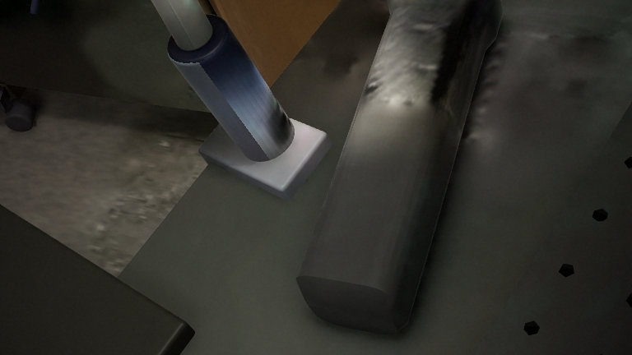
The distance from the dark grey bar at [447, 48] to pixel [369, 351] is 126 millimeters.
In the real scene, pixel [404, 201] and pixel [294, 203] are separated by 71 millimeters, point to point.
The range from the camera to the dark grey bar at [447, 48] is 369 millimeters.
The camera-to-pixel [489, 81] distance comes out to 397 millimeters.
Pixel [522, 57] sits 398 millimeters from the camera.
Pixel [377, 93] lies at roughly 366 millimeters from the camera.
